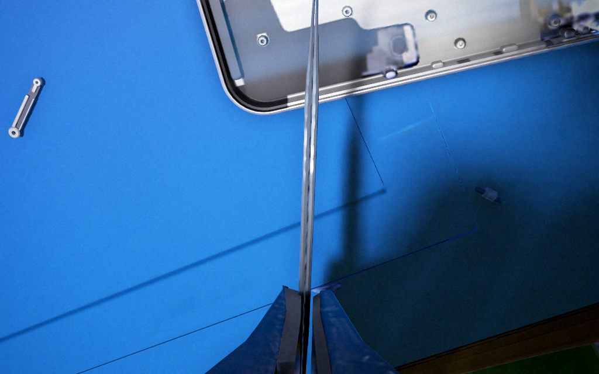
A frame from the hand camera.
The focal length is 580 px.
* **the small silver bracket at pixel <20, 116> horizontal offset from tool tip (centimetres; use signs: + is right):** -8.0
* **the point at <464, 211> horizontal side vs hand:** right
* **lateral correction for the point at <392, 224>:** right
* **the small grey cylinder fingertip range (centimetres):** 5.9
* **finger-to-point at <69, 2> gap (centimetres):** 9.5
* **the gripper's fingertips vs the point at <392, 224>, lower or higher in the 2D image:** lower
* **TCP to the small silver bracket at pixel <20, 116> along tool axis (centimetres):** 4.4
